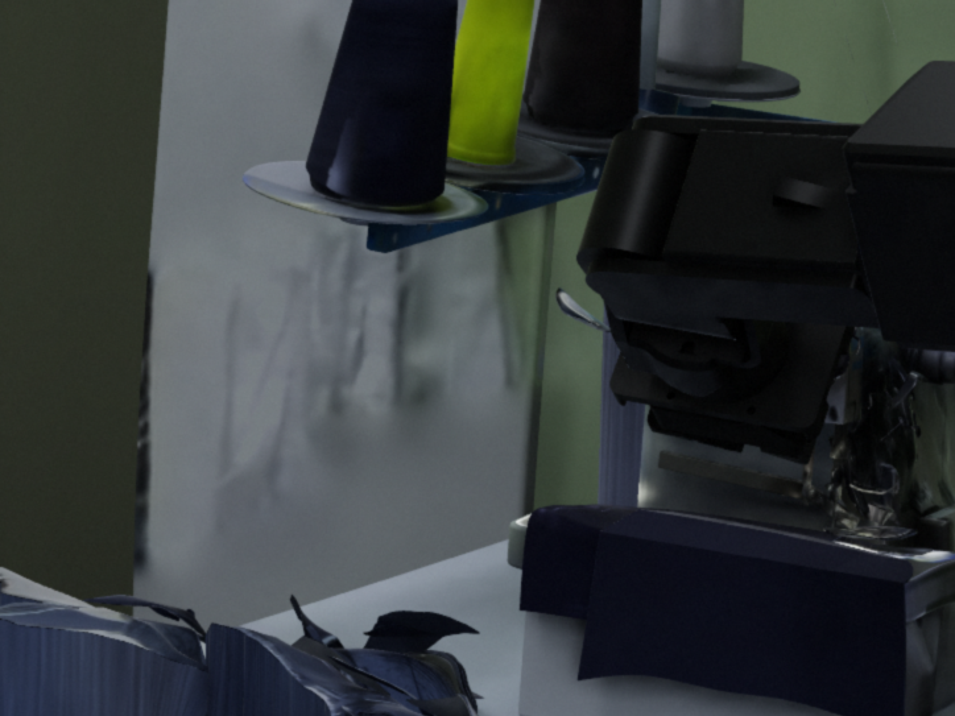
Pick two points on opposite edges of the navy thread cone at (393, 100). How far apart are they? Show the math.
Physical size ≈ 6.7 cm
Edges: (324, 96), (451, 105)
Size in the image = √((451 - 324)² + (105 - 96)²) = 127 px
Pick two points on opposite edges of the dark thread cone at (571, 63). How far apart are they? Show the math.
Physical size ≈ 6.4 cm
Edges: (529, 62), (639, 65)
Size in the image = √((639 - 529)² + (65 - 62)²) = 110 px
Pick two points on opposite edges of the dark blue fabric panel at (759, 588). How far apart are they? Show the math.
Physical size ≈ 8.6 cm
Edges: (741, 693), (770, 529)
Size in the image = √((770 - 741)² + (693 - 529)²) = 167 px
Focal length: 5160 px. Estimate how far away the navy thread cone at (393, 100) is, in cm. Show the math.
Depth = focal length · physical size / size in the image = 5160 · 6.7 / 127 = 272.2 cm
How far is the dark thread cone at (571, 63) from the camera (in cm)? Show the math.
Depth = focal length · physical size / size in the image = 5160 · 6.4 / 110 = 300.2 cm
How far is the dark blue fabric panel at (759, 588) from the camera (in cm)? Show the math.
Depth = focal length · physical size / size in the image = 5160 · 8.6 / 167 = 265.7 cm
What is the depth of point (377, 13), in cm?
270.4
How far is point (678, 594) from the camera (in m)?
2.56
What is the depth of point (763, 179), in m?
2.21
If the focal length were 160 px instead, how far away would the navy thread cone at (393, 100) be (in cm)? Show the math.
Depth = focal length · physical size / size in the image = 160 · 6.7 / 127 = 8.4 cm
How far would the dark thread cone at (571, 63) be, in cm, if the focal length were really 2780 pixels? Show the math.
Depth = focal length · physical size / size in the image = 2780 · 6.4 / 110 = 161.7 cm
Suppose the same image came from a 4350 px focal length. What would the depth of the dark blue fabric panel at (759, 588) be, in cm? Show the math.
Depth = focal length · physical size / size in the image = 4350 · 8.6 / 167 = 224.0 cm
